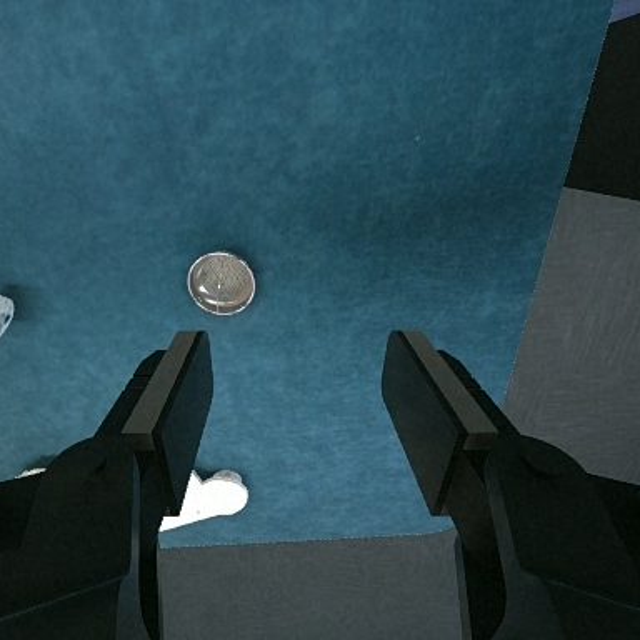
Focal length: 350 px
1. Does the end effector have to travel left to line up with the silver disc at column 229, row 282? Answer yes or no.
yes
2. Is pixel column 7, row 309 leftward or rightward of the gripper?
Left for pixel column 7, row 309.
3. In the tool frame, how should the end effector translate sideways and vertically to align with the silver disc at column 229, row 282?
Shift 4.6 cm to the left and 4.9 cm down.
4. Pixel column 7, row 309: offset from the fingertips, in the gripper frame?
In the end effector's own frame, reaching pixel column 7, row 309 takes a move of 21.4 cm to the left, 6.3 cm down and 16.4 cm forward.
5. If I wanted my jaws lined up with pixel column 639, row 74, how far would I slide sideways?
About 29.6 cm to the right, I think.
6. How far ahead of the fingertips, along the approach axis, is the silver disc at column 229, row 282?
Close to 18.4 cm.
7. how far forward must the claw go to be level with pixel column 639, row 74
About 27.7 cm.
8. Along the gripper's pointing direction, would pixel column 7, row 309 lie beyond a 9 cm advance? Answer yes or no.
yes
